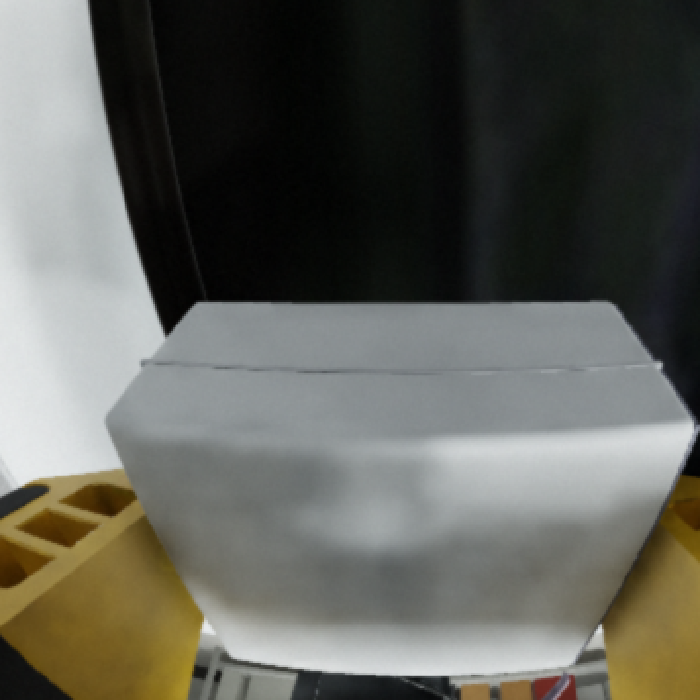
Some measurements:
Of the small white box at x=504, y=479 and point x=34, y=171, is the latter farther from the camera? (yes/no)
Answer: yes
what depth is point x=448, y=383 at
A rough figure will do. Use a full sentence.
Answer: Seen from the camera, point x=448, y=383 lies at a depth of 0.06 m.
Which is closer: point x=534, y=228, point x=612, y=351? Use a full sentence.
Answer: When point x=534, y=228 and point x=612, y=351 are compared by distance to the camera, the closer is point x=612, y=351.
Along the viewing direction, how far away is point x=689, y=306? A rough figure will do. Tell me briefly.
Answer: The z-distance from the camera to point x=689, y=306 is 0.20 m.
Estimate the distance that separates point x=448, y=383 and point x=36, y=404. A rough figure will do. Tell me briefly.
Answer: The distance from point x=448, y=383 to point x=36, y=404 is 0.33 m.
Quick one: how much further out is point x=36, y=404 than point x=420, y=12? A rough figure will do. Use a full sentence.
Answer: Taking point x=420, y=12 as the reference, point x=36, y=404 is farther away by 0.15 m.
